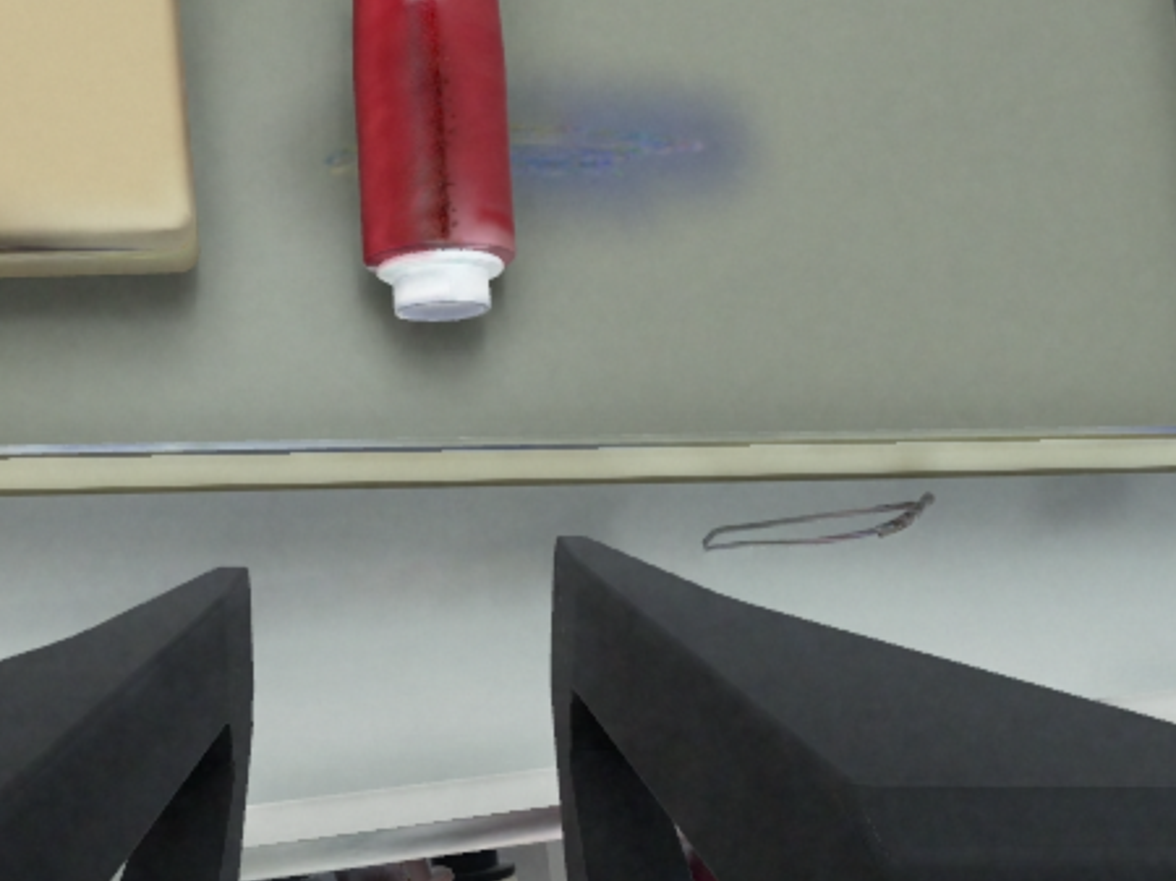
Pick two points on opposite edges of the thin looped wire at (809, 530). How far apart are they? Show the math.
Physical size ≈ 3.3 cm
Endpoints: (703, 548), (924, 511)
Apparent size = √((924 - 703)² + (548 - 511)²) = 224 px
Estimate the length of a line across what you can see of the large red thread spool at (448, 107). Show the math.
Physical size ≈ 2.1 cm
Endpoints: (355, 112), (506, 104)
Apparent size = √((506 - 355)² + (112 - 104)²) = 151 px
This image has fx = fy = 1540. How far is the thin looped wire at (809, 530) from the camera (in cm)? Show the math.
Depth = focal length · physical size / apparent size = 1540 · 3.3 / 224 = 22.7 cm
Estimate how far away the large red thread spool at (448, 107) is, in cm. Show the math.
Depth = focal length · physical size / apparent size = 1540 · 2.1 / 151 = 21.4 cm
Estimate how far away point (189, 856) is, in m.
0.11
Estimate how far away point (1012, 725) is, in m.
0.06
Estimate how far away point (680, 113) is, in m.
0.23
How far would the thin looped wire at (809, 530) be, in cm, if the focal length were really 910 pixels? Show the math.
Depth = focal length · physical size / apparent size = 910 · 3.3 / 224 = 13.4 cm
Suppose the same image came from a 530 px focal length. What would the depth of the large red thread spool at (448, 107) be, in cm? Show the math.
Depth = focal length · physical size / apparent size = 530 · 2.1 / 151 = 7.4 cm
